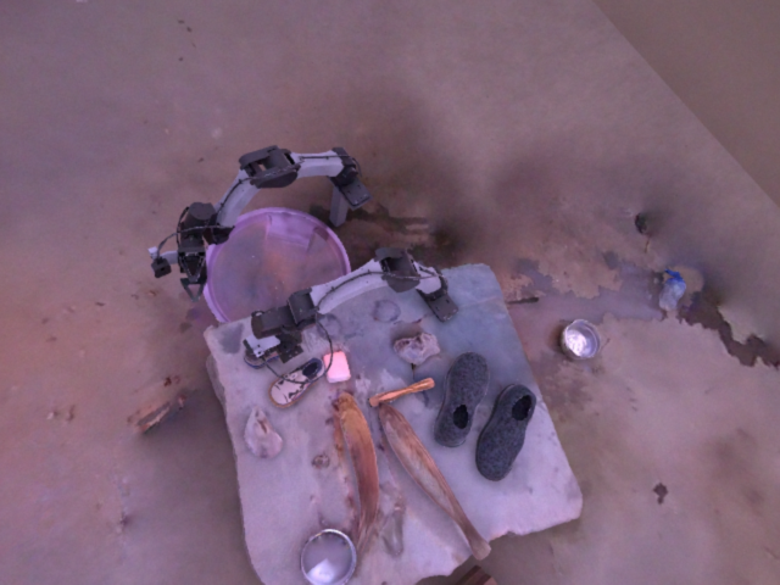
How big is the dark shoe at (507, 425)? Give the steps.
Physical size ≈ 27.6 cm
Endpoints: (484, 477), (525, 386)
Size in pixels = √((525 - 484)² + (477 - 386)²) = 100 px
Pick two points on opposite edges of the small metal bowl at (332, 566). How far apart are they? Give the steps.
Physical size ≈ 14.3 cm
Endpoints: (299, 556), (355, 556)
Size in pixels = 355 - 299 = 56 px
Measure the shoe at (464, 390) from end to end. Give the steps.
Physical size ≈ 27.9 cm
Endpoints: (450, 447), (474, 352)
Size in pixels = √((474 - 450)² + (447 - 352)²) = 98 px
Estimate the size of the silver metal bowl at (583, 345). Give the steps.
Physical size ≈ 15.7 cm
Endpoints: (559, 339), (600, 339)
Size in pixels = 600 - 559 = 41 px
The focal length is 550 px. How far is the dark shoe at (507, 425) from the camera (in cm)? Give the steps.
Distance from the camera = focal length · physical size / size in pixels = 550 · 27.6 / 100 = 151.8 cm
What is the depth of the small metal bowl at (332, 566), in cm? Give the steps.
Distance from the camera = focal length · physical size / size in pixels = 550 · 14.3 / 56 = 140.4 cm
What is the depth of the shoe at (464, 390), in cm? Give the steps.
Distance from the camera = focal length · physical size / size in pixels = 550 · 27.9 / 98 = 156.6 cm
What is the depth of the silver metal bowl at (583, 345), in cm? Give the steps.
Distance from the camera = focal length · physical size / size in pixels = 550 · 15.7 / 41 = 210.6 cm
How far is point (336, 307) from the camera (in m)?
1.624
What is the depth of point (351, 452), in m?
1.451
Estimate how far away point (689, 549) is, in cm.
192.0
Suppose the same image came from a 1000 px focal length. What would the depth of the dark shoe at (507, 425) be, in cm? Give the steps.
Distance from the camera = focal length · physical size / size in pixels = 1000 · 27.6 / 100 = 276.0 cm
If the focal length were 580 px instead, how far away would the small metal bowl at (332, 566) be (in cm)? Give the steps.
Distance from the camera = focal length · physical size / size in pixels = 580 · 14.3 / 56 = 148.1 cm
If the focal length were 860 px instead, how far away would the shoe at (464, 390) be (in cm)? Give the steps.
Distance from the camera = focal length · physical size / size in pixels = 860 · 27.9 / 98 = 244.8 cm
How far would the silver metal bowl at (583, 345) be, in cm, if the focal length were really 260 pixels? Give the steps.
Distance from the camera = focal length · physical size / size in pixels = 260 · 15.7 / 41 = 99.6 cm
